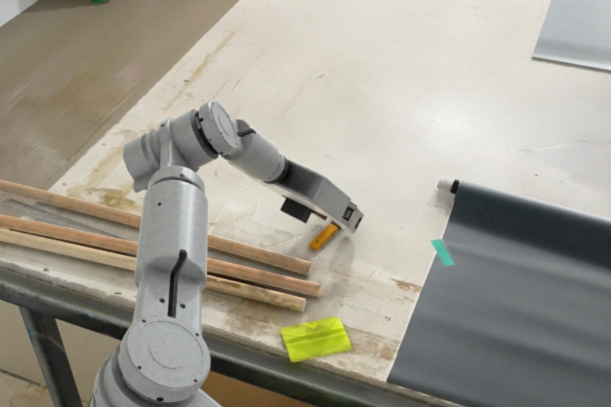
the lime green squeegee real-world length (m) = 0.09
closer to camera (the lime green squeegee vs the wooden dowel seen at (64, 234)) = lime green squeegee
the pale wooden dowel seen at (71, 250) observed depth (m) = 1.25
